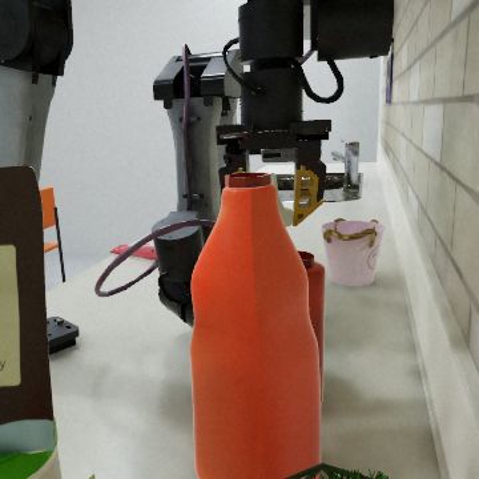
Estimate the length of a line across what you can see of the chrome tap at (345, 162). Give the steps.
Physical size ≈ 18.8 cm
Endpoints: (345, 140), (345, 191)
Size in the image = 191 - 140 = 51 px
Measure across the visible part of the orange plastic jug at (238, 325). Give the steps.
Physical size ≈ 8.3 cm
Endpoints: (194, 325), (311, 325)
Size in the image = 311 - 194 = 117 px
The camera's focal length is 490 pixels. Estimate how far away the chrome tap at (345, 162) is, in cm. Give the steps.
Depth = focal length · physical size / size in the image = 490 · 18.8 / 51 = 180.6 cm
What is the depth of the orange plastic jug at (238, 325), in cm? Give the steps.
Depth = focal length · physical size / size in the image = 490 · 8.3 / 117 = 34.8 cm
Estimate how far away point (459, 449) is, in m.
0.342
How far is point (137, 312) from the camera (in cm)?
75.4
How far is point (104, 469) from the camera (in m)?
0.414
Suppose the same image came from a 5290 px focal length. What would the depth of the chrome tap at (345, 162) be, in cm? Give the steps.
Depth = focal length · physical size / size in the image = 5290 · 18.8 / 51 = 1950.0 cm
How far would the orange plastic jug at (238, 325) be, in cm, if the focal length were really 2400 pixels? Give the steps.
Depth = focal length · physical size / size in the image = 2400 · 8.3 / 117 = 170.3 cm
